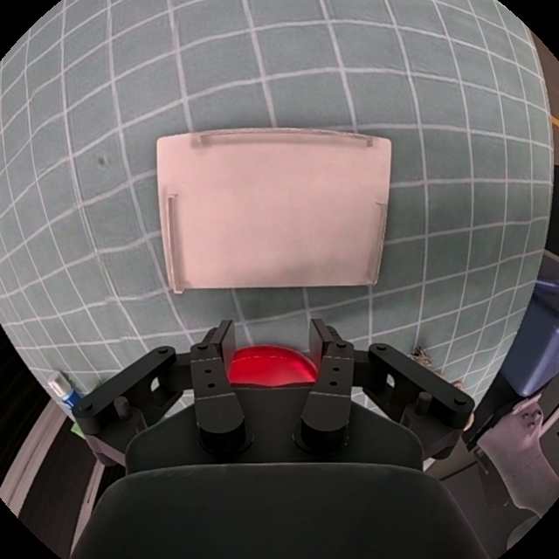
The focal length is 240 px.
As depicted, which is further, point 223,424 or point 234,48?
point 234,48

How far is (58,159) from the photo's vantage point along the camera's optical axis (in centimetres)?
11.2

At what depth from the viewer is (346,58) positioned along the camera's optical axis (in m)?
0.101

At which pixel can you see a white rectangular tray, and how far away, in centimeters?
(210, 182), 13.0 centimeters

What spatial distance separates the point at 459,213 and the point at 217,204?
0.173 m

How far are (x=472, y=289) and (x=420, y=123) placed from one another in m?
0.151

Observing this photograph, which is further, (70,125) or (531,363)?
(531,363)

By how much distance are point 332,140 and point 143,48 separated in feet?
0.460

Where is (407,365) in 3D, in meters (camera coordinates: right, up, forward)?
(0.052, -0.035, 0.086)

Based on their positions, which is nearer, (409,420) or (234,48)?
(409,420)

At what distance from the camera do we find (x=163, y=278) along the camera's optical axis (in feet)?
0.512

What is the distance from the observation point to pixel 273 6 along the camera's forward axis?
82 mm

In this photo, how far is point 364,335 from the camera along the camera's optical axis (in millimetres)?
188

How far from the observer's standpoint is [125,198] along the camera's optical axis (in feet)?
0.432

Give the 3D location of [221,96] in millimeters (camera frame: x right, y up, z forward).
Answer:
(-34, 106, 111)

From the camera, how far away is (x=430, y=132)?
0.121m

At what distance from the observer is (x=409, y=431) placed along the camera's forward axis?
0.173 feet

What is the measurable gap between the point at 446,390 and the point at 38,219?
11.10 inches
